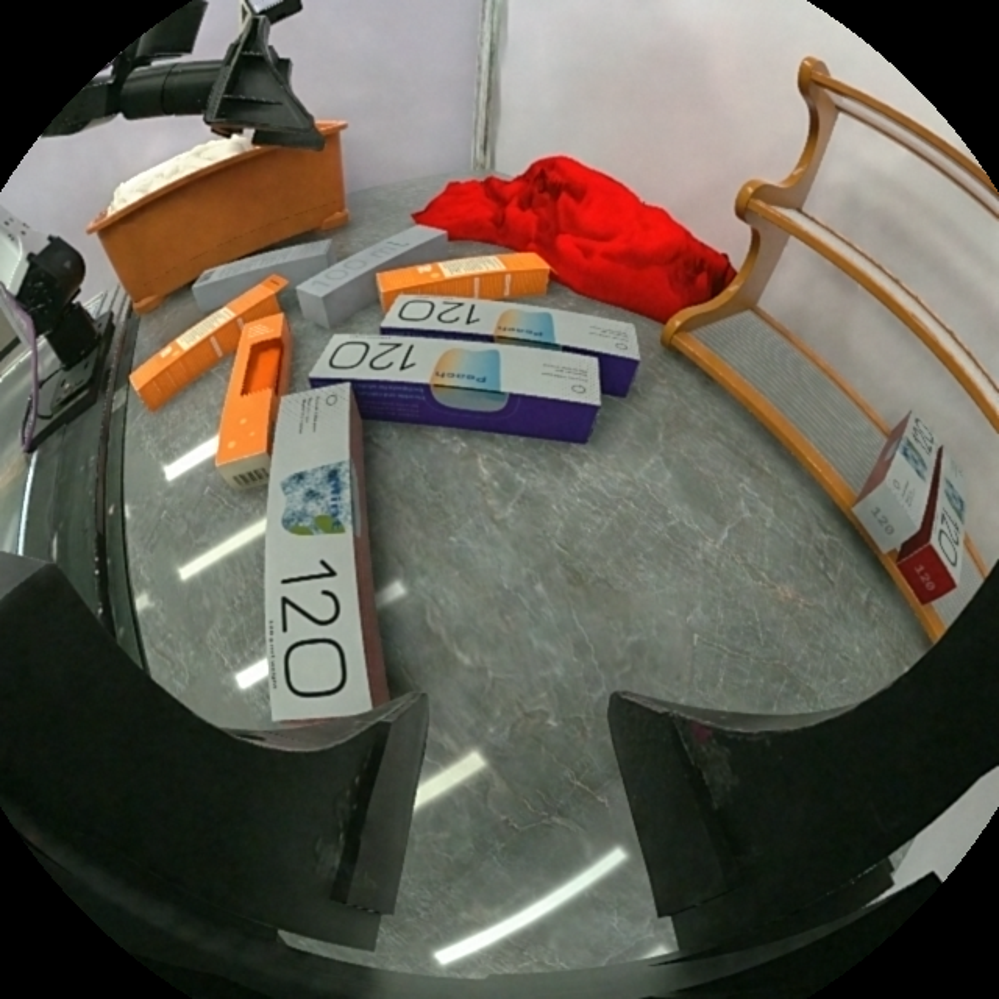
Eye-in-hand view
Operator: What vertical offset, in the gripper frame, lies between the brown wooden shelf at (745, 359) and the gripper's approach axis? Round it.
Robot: Up: 0.09 metres
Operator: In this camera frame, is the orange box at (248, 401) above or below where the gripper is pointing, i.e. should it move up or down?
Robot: Up
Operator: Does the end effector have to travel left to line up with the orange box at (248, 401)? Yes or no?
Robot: Yes
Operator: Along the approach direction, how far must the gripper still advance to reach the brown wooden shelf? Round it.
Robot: 0.25 metres
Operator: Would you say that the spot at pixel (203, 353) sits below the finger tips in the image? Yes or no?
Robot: No
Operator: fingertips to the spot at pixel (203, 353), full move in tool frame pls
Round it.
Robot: Left: 0.27 metres, up: 0.10 metres and forward: 0.23 metres
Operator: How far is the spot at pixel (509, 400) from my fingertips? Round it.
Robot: 0.17 metres
